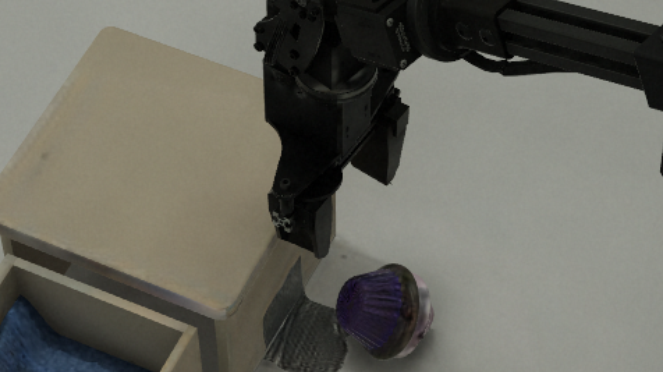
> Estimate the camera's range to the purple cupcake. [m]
1.42
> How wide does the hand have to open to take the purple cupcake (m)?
0.05
